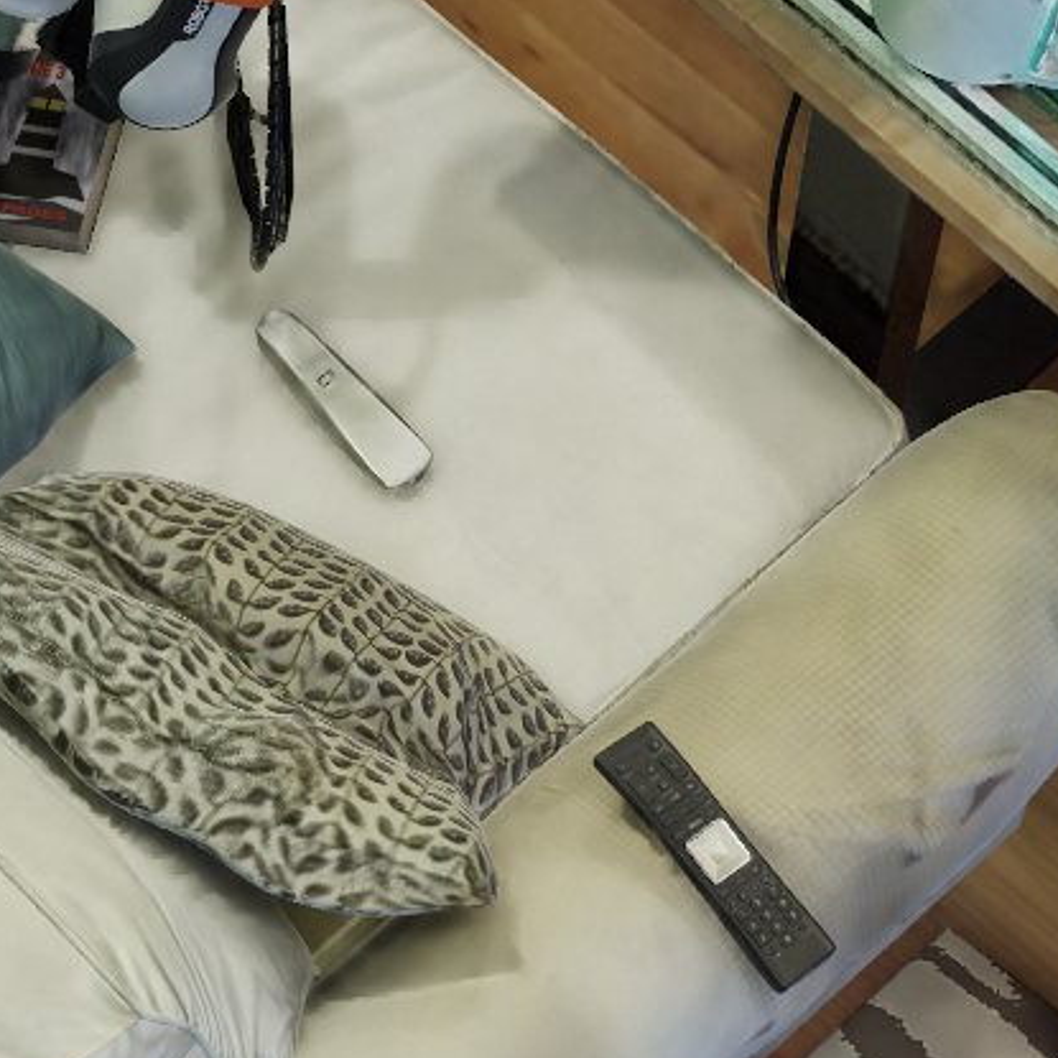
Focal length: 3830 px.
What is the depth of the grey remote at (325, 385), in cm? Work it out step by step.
True size ≈ 17.0 cm
Edges: (262, 318), (417, 483)
Apparent size = √((417 − 262)² + (483 − 318)²) = 226 px
Depth = focal length × true size / apparent size = 3830 × 17.0 / 226 = 288.1 cm
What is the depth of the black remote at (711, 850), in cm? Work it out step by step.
True size ≈ 18.8 cm
Edges: (622, 739), (809, 973)
Apparent size = √((809 − 622)² + (973 − 739)²) = 300 px
Depth = focal length × true size / apparent size = 3830 × 18.8 / 300 = 240.0 cm
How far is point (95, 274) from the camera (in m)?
2.787
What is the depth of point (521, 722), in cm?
260.7
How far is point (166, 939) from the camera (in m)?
2.196
